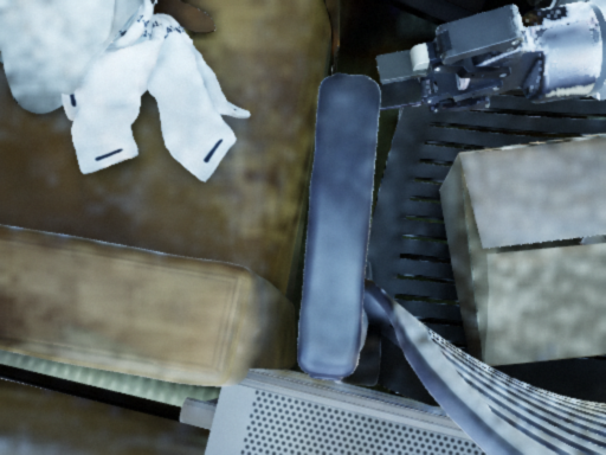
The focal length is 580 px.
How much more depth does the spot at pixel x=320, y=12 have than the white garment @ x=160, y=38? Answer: Just about 117 millimetres.
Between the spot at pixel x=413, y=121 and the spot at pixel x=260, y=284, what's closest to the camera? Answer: The spot at pixel x=260, y=284 is nearer the lens.
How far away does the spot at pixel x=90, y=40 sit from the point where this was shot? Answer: 713 millimetres or so.
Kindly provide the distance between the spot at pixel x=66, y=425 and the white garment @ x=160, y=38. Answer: I'd say 519 millimetres.
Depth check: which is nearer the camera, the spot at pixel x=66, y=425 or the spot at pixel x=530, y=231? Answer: the spot at pixel x=530, y=231
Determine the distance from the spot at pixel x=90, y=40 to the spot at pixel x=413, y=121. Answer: roughly 421 millimetres
